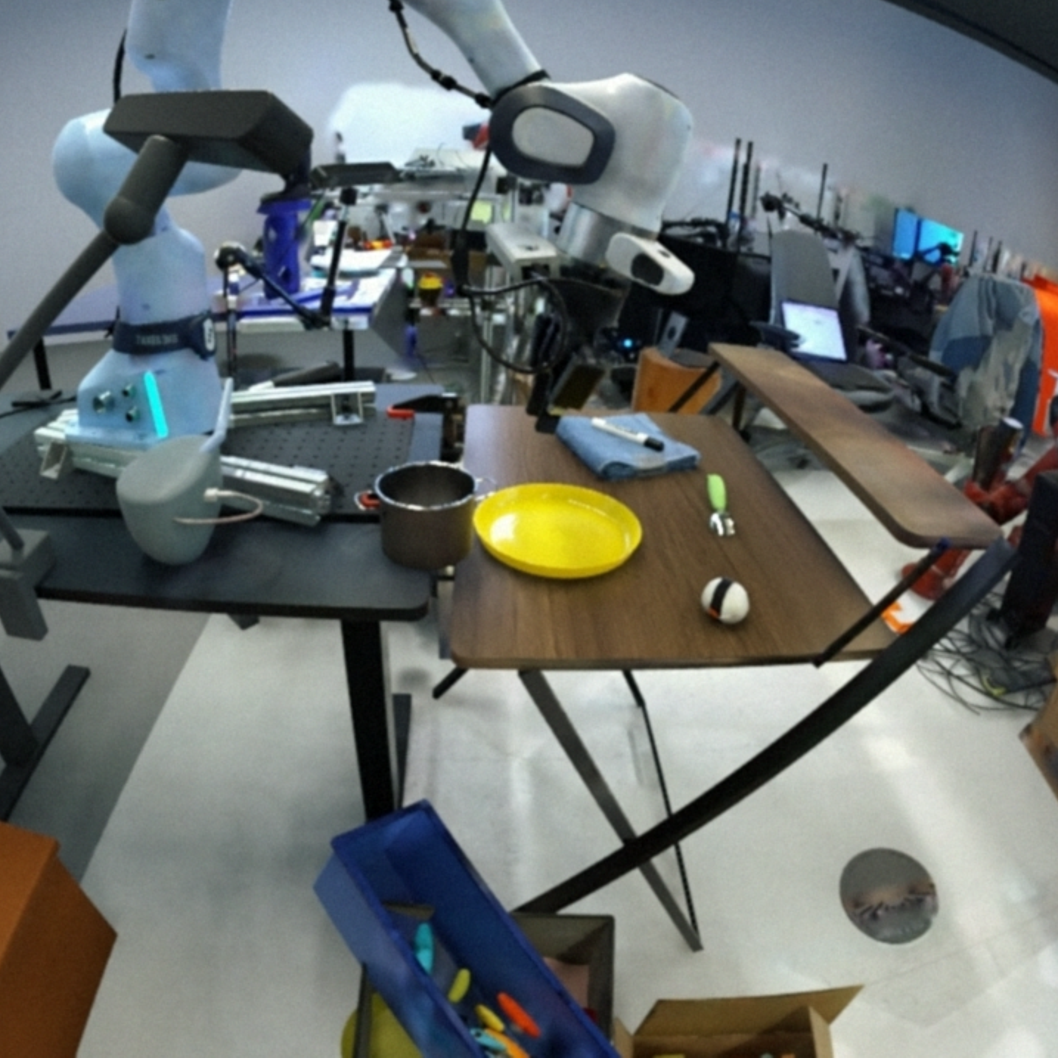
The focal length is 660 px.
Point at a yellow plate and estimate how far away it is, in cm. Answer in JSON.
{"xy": [574, 523], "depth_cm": 75.1}
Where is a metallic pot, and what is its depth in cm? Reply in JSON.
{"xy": [431, 509], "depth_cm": 57.7}
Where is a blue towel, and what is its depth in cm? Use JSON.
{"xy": [586, 441], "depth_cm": 91.5}
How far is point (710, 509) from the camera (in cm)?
80.1
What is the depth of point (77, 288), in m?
0.311
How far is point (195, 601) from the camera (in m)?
0.556
